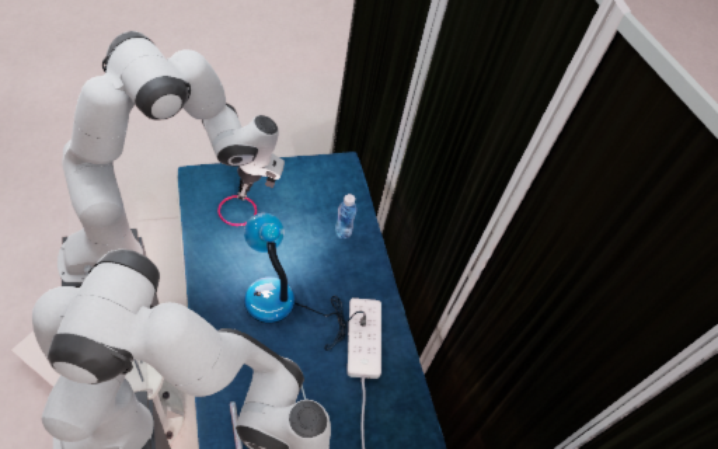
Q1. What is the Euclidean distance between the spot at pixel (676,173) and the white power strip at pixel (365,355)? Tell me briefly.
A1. Around 0.94 m.

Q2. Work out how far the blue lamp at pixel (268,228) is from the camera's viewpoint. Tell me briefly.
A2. Somewhere near 1.59 m.

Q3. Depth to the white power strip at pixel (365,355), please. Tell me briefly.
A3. 1.68 m or so.

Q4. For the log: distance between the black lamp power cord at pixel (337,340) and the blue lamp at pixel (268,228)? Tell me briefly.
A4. About 0.38 m, straight-line.

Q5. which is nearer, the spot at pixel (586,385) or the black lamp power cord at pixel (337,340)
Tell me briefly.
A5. The spot at pixel (586,385).

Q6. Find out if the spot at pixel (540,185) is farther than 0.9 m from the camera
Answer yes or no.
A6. Yes.

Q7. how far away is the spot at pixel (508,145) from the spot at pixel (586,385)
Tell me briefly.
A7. Looks like 0.57 m.

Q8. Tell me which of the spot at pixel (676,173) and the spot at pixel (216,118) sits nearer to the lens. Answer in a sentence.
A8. It's the spot at pixel (676,173).

